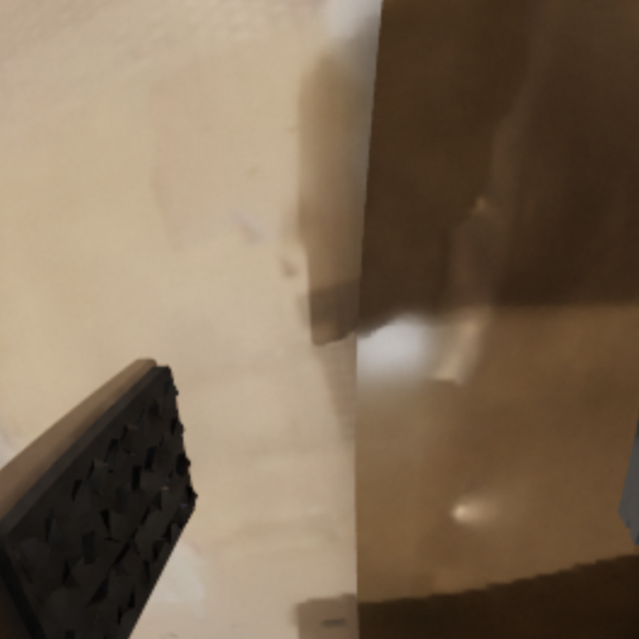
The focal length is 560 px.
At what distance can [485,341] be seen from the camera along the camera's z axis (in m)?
0.094

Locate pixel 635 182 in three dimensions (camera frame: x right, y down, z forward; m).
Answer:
(0.055, -0.027, 0.088)

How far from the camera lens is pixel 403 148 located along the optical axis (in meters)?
0.093

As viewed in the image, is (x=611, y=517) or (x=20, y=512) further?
(x=611, y=517)

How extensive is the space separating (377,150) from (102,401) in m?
0.061

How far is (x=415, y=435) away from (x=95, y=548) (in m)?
0.069

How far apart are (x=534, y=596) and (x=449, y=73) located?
11.9 cm

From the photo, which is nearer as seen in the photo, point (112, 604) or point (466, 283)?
point (112, 604)

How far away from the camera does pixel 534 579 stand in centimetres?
11.6

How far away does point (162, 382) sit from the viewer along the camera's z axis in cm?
6.9

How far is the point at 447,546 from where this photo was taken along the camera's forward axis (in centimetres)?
11.5

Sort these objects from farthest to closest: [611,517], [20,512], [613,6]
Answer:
[611,517] → [613,6] → [20,512]

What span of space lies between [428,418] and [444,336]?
0.017m

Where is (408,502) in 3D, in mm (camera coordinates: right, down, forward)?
(18, 38, 111)

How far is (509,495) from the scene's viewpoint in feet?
0.350

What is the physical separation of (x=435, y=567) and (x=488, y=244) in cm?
7.5

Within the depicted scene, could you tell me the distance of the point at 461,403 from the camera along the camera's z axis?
98 mm

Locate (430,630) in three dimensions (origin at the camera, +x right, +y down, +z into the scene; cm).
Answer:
(2.7, 7.9, 12.5)

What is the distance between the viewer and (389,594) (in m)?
0.123

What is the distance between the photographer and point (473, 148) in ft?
0.295

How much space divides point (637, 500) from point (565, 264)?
0.144 ft

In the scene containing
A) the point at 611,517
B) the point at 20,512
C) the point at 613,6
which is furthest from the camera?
the point at 611,517
